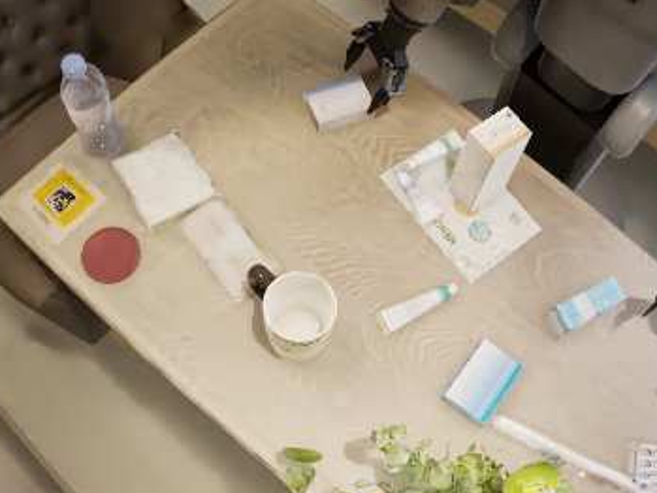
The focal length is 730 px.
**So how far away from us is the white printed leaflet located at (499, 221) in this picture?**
Its depth is about 1101 mm.

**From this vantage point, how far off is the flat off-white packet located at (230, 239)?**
1048 mm.

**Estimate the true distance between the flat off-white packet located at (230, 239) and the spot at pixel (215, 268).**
Best guess: 48 mm.

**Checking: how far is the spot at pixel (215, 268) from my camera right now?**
The camera is 1031 mm from the spot at pixel (215, 268).

